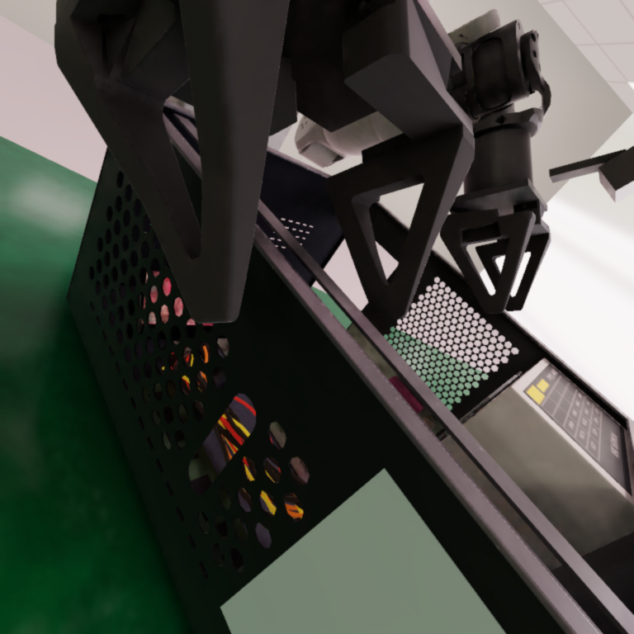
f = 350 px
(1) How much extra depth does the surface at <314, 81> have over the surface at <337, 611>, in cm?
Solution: 2.5 cm
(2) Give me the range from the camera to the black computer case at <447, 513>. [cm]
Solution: 9.3 cm
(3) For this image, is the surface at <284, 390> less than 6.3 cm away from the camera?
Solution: no
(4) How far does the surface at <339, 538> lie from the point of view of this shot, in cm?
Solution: 11.5 cm
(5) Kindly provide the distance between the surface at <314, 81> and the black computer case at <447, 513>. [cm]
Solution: 15.8 cm
